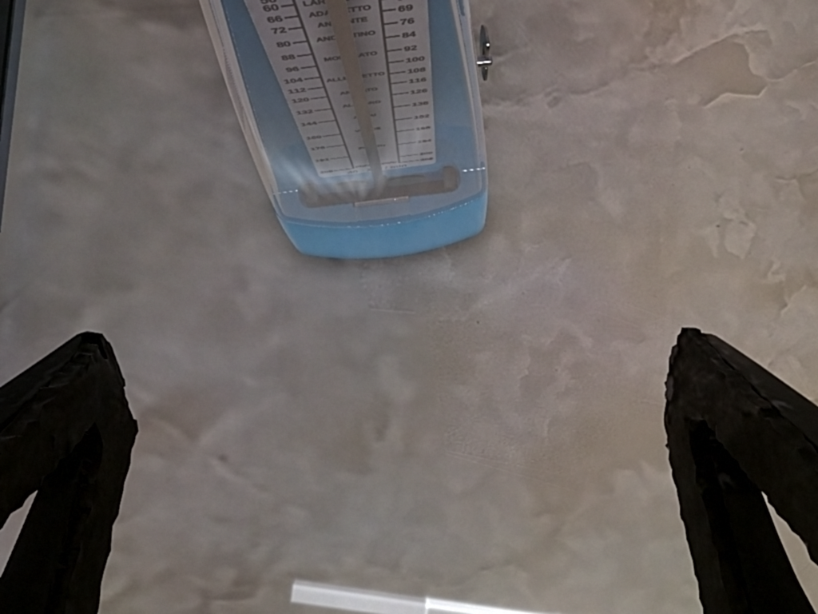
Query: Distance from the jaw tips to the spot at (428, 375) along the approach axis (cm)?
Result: 11.4 centimetres
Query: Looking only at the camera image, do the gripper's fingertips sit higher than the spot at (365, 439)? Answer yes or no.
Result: Yes
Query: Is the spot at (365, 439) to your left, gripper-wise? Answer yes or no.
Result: Yes
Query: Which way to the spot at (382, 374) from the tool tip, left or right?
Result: Left
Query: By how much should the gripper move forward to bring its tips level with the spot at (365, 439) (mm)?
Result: 92 millimetres
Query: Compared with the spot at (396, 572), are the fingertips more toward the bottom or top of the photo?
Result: Top
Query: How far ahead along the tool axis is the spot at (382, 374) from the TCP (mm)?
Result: 114 millimetres
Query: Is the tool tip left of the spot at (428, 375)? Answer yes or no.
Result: Yes
